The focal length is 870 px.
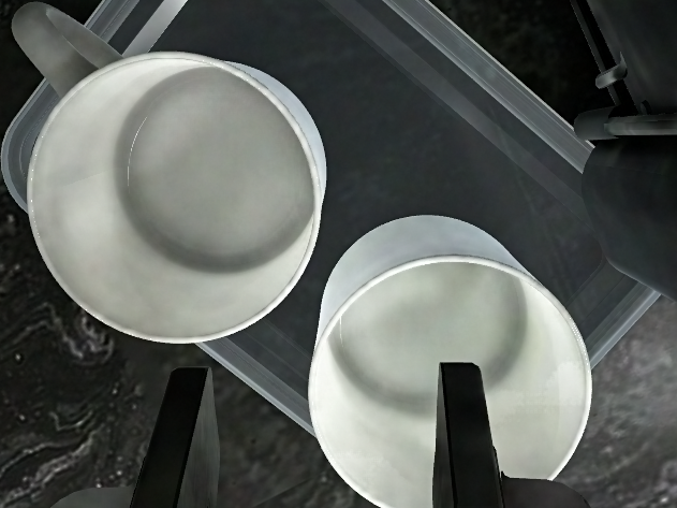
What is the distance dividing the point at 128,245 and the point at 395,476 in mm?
117

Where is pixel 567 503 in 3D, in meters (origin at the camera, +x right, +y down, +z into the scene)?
(0.032, 0.035, 0.122)

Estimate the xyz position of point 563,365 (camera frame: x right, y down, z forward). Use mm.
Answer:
(68, 34, 264)

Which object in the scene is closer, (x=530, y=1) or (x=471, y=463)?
(x=471, y=463)

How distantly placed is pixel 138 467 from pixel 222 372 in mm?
52

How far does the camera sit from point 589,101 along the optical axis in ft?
1.036

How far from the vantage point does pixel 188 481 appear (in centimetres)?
12.8

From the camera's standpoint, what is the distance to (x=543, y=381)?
11.15 inches

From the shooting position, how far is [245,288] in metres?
0.283

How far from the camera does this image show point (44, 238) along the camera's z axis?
23.8cm

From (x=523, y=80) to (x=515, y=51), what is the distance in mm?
11

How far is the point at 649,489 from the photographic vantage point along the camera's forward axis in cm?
34.5

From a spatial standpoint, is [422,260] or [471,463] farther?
[422,260]

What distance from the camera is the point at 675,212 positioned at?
0.232m

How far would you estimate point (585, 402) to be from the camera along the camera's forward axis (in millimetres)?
242

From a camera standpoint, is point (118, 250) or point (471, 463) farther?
point (118, 250)

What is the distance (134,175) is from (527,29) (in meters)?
0.150
